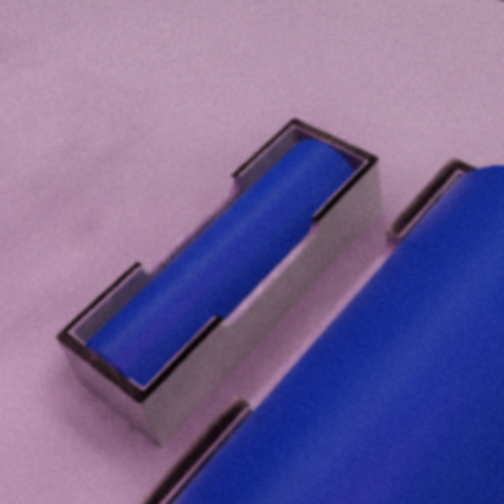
End to end, the thin blue rod @ <216, 259> spans about 49 millimetres.
To fit around the thin blue rod @ <216, 259>, the fingers should spread 12 millimetres.
Of the large blue cylinder @ <467, 389> and the thin blue rod @ <216, 259>, the more distant from the viewpoint is the thin blue rod.
